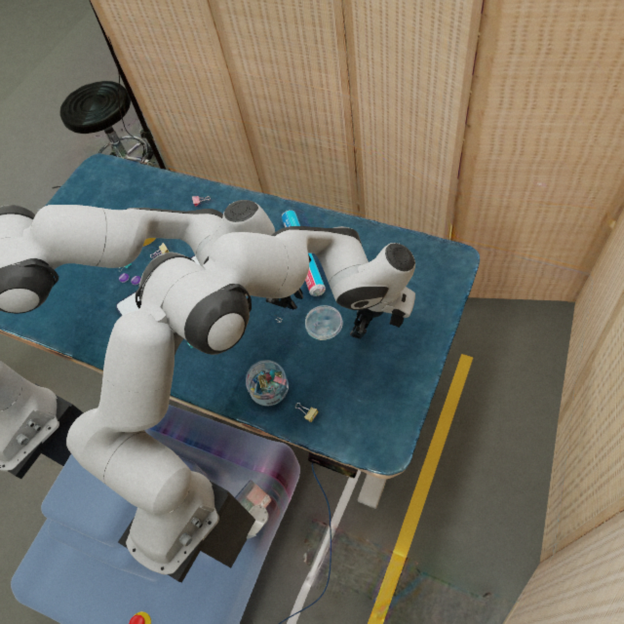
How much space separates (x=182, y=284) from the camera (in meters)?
0.881

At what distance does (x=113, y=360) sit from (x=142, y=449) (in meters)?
0.193

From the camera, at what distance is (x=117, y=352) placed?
86.4 cm

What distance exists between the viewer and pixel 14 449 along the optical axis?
138.6 cm

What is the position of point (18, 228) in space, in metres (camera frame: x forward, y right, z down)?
(1.015, -0.529, -0.150)

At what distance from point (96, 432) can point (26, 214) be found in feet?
1.423

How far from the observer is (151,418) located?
925mm

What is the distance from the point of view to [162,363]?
0.885 meters

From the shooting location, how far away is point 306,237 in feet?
3.559

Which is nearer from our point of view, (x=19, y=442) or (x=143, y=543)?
(x=143, y=543)

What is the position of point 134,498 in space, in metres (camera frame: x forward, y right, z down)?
(0.949, -0.299, 0.314)

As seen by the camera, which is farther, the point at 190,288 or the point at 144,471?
the point at 144,471

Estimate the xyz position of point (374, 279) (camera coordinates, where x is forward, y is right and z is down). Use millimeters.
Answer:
(1152, 128, -67)

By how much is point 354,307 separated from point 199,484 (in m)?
0.517

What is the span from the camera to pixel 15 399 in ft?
4.355

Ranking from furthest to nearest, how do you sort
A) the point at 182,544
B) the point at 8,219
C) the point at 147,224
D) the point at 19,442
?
the point at 19,442 > the point at 182,544 > the point at 147,224 > the point at 8,219

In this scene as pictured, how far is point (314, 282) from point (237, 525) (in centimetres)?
67.3

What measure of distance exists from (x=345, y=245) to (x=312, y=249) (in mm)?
74

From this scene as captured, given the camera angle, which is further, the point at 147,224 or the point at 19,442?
the point at 19,442

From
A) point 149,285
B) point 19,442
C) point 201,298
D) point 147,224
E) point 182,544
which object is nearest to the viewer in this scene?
point 201,298

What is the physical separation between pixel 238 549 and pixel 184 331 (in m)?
0.929

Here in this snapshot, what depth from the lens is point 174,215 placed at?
120.0 cm

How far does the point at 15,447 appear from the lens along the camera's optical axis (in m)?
1.384
